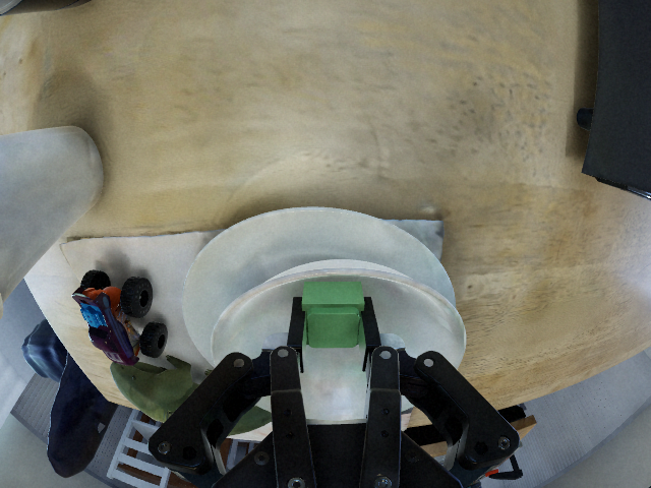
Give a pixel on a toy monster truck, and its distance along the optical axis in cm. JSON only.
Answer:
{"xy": [135, 292], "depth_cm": 15.3}

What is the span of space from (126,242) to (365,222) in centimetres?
15.2

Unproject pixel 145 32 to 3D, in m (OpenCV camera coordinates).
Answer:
(-0.094, -0.111, 0.101)

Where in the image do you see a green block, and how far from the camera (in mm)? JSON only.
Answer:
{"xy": [340, 313], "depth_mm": 138}

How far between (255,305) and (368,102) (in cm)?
12.1

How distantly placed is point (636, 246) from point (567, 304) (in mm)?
105

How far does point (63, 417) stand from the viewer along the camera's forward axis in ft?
1.29

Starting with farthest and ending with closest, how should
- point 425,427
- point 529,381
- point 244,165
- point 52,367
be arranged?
point 52,367, point 425,427, point 529,381, point 244,165

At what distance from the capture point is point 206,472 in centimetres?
7.1

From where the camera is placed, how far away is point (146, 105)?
12.1cm

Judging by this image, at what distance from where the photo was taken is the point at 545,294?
0.603 feet

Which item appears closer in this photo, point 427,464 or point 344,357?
point 427,464

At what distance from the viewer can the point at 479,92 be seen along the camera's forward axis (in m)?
0.12

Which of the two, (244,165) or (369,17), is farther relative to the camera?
(244,165)

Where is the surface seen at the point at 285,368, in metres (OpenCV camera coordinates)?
(-0.016, 0.050, 0.108)

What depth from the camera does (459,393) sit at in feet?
0.30

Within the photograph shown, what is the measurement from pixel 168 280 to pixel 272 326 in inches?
3.02

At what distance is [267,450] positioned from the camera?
78 millimetres

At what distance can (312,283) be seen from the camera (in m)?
0.16
